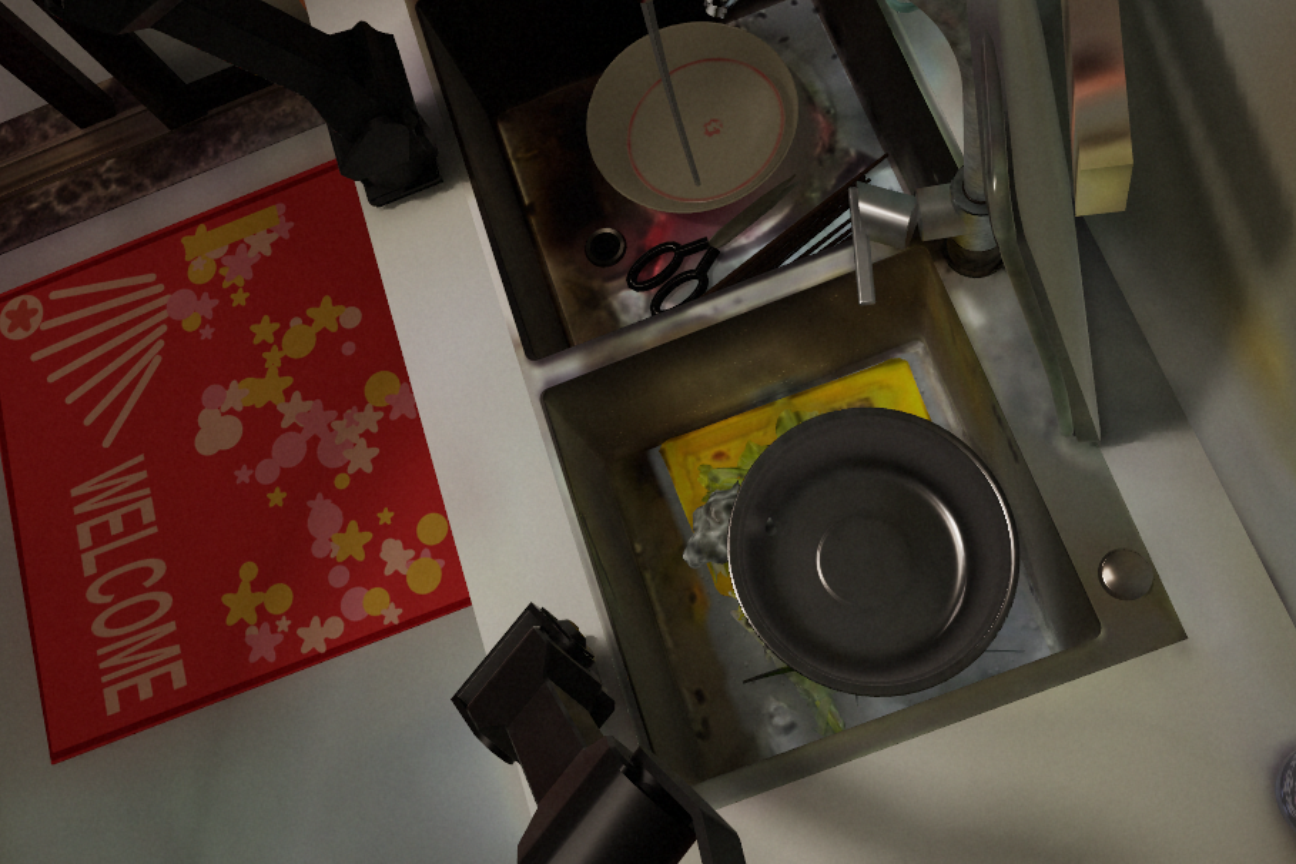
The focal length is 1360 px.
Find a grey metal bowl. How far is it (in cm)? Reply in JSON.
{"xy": [859, 580], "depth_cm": 115.8}
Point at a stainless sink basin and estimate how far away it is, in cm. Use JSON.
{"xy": [732, 379], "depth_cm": 117.7}
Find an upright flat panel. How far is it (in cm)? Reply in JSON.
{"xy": [1050, 305], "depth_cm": 72.8}
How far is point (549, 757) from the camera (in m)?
0.71
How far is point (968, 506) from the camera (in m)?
1.15
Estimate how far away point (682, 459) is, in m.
1.24
